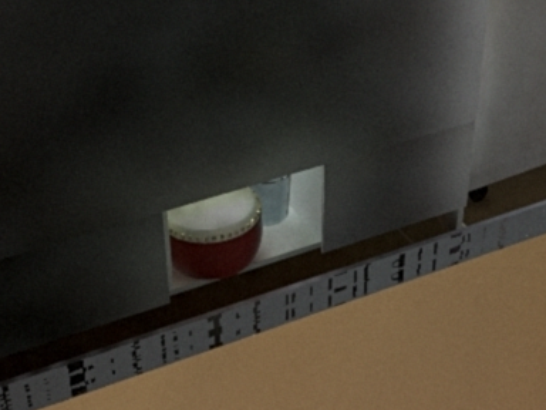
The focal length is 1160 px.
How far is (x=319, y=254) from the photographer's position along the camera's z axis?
206.3cm

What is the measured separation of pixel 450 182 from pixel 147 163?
586mm

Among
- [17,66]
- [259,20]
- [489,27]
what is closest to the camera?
[17,66]

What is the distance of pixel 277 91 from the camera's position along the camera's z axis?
1.726m

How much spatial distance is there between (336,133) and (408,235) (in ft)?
1.184

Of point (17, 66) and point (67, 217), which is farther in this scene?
point (67, 217)

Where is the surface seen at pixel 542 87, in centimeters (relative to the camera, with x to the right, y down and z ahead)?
(48.4, -21.1, 206.7)

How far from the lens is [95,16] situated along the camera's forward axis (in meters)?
1.524

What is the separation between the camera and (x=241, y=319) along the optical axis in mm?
1859

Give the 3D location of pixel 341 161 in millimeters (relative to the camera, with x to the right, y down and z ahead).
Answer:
(111, -70, 1862)

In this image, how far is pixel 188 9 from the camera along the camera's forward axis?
158.1 cm

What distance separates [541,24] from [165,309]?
2.643ft

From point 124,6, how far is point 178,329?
533mm

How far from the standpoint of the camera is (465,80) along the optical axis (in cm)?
189.0

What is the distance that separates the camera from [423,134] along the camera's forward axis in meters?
1.911

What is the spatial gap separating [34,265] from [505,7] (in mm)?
874

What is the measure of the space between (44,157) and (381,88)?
1.782 feet

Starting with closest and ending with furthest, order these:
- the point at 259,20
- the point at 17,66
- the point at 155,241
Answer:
1. the point at 17,66
2. the point at 259,20
3. the point at 155,241

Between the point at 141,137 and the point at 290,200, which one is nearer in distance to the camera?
the point at 141,137

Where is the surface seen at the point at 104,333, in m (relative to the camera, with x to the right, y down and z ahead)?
(-0.275, 0.210, 1.899)

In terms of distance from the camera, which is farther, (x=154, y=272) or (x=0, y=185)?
(x=154, y=272)

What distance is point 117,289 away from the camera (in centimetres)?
178.8

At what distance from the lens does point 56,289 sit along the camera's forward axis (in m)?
1.734
